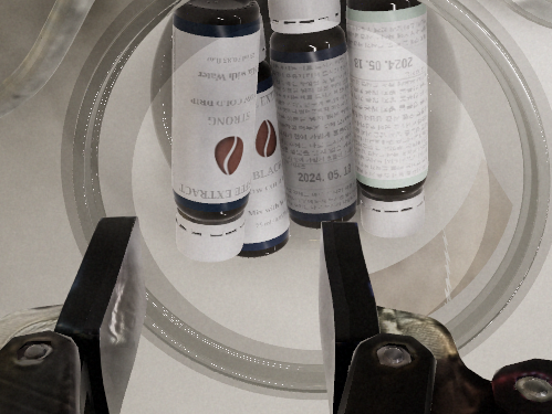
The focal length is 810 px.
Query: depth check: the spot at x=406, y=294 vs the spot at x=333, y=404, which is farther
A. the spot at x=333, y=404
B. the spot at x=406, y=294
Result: B
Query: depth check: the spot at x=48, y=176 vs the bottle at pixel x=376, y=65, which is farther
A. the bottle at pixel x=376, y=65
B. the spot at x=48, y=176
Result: B
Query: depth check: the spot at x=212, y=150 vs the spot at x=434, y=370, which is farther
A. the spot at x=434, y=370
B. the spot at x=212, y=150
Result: B
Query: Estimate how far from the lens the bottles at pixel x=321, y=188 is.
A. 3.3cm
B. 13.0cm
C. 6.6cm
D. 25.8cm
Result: D
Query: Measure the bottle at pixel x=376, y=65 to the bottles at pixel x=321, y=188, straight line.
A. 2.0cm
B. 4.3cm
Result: B
